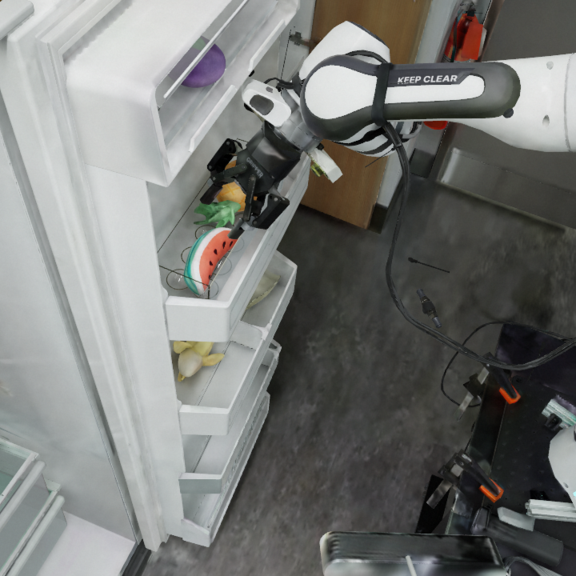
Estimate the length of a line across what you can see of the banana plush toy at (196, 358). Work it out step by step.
Physical size: about 9.4 cm
Opposite edges: (178, 361), (223, 354)
Size in the image = sqrt((223 - 178)^2 + (361 - 354)^2) = 46 px
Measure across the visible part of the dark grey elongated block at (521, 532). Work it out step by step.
Physical size: about 15.7 cm
Opposite edges: (475, 514), (563, 549)
Size in the image = sqrt((563 - 475)^2 + (549 - 514)^2) = 95 px
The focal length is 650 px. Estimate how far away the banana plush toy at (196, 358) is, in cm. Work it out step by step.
Depth = focal length * physical size / size in the image = 650 * 9.4 / 46 = 132.8 cm
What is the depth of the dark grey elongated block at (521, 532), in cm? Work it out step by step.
Depth = focal length * physical size / size in the image = 650 * 15.7 / 95 = 107.4 cm
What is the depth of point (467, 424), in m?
2.35
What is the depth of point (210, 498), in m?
1.84
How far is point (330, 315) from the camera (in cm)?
254.8
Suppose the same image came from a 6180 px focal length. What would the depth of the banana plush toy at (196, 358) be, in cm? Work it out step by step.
Depth = focal length * physical size / size in the image = 6180 * 9.4 / 46 = 1262.9 cm
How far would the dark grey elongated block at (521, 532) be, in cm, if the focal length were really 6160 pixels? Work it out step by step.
Depth = focal length * physical size / size in the image = 6160 * 15.7 / 95 = 1018.0 cm
